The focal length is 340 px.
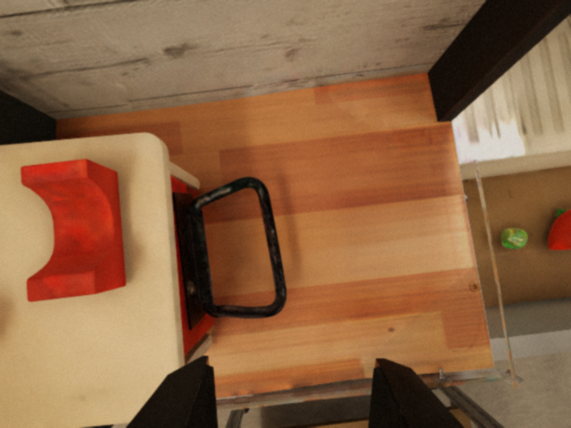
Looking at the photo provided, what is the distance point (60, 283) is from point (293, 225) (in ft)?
0.567

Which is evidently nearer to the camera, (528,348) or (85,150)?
(85,150)

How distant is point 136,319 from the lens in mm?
173

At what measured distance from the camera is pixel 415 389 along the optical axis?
77 millimetres

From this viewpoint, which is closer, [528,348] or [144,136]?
[144,136]

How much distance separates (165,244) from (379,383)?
13.0 cm

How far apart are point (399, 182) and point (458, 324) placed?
125mm

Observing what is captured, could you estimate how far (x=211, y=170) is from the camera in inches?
11.25

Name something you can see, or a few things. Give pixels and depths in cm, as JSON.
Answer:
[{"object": "red arch block", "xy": [79, 197], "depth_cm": 16.2}, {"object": "drawer", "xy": [194, 286], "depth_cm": 22.6}]

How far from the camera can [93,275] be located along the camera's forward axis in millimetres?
146

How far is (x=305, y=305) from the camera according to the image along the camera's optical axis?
0.275 m

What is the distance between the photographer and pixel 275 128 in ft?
0.946

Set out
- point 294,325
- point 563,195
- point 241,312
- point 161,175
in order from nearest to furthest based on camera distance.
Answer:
point 161,175, point 241,312, point 294,325, point 563,195

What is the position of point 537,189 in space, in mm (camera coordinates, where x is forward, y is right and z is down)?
(390, 293, -29)

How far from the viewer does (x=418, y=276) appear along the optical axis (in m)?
0.277

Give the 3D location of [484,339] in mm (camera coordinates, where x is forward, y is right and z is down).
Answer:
(272, 161, 102)

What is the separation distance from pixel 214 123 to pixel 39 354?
0.201 meters

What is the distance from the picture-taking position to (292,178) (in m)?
0.285
